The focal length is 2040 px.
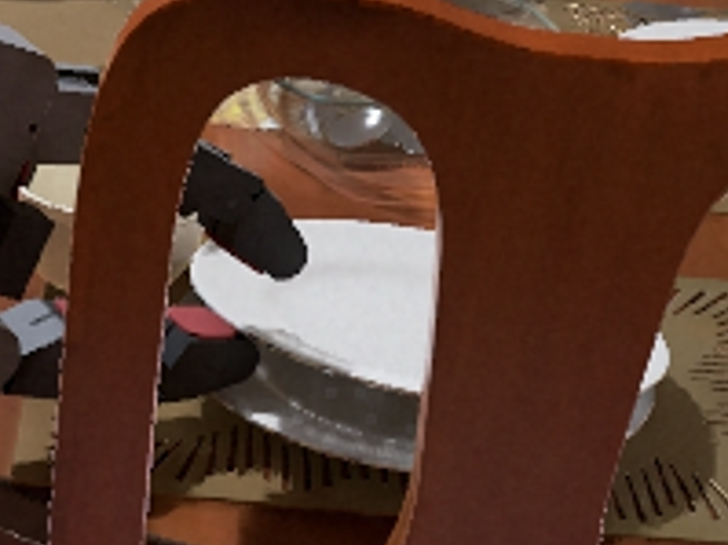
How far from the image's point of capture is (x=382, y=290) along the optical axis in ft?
3.915

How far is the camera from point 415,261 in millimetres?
1223

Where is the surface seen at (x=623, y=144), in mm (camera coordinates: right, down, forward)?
(97, -49, 788)

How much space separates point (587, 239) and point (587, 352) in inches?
2.07

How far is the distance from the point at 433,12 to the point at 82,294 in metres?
0.183

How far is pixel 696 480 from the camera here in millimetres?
1088

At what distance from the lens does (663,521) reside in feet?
3.429

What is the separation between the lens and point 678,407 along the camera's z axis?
3.786ft

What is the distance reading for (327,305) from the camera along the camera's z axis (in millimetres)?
1153

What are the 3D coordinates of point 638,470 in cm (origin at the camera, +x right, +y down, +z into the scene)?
(14.0, 10.1, 108.7)

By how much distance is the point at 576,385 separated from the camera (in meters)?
0.845

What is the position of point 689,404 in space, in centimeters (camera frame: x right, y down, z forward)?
(17.7, 7.1, 115.9)

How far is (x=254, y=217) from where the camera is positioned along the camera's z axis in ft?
3.346

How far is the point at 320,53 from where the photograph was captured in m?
0.766
